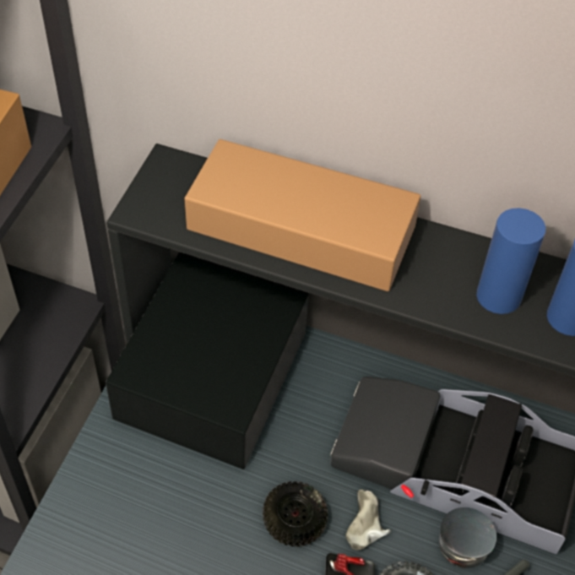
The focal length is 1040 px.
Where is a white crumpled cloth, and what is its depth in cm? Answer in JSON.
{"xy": [362, 525], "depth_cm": 158.5}
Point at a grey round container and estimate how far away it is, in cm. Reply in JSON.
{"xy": [469, 534], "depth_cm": 153.1}
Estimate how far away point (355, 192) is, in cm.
147.4
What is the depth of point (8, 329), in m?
2.054
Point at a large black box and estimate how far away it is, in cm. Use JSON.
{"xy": [226, 371], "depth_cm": 165.6}
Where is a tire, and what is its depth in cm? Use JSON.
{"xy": [309, 499], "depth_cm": 160.2}
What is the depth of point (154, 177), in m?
1.620
